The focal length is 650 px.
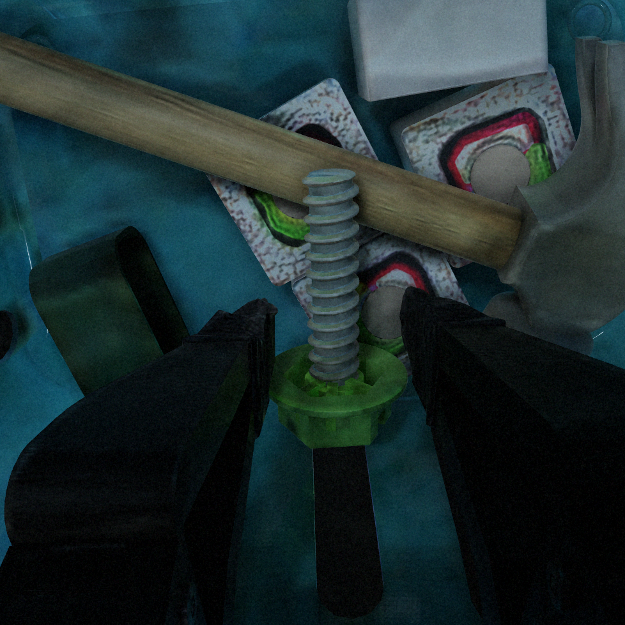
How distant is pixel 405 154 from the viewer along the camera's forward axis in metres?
0.157

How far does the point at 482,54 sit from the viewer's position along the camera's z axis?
130 millimetres

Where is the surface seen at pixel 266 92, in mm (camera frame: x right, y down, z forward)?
(-12, -57, 167)

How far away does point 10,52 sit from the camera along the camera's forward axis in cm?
13.5

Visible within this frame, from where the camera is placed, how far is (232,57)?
0.539ft

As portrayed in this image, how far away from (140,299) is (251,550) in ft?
0.257

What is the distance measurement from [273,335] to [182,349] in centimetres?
3.2

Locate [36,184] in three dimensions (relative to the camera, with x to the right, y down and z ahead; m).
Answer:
(-0.074, -0.035, 0.174)

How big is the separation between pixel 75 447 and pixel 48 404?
0.380 feet

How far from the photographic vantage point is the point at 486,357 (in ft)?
0.327

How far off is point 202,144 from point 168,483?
0.084 meters

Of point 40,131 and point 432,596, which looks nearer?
point 432,596

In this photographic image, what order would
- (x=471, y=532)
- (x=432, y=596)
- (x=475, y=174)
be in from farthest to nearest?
(x=475, y=174) > (x=432, y=596) > (x=471, y=532)

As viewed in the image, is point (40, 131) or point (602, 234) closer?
point (602, 234)

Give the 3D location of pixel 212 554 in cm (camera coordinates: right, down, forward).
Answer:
(-1.6, 3.9, 10.5)

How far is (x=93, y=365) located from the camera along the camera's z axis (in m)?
0.162

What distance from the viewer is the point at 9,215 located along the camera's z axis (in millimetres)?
175

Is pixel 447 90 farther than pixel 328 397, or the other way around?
pixel 447 90

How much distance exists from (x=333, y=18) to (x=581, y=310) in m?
0.093

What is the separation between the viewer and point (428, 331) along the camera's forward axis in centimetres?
12.4

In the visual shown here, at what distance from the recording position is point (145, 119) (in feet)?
0.446

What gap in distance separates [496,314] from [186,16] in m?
0.106

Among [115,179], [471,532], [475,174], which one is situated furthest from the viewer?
[115,179]
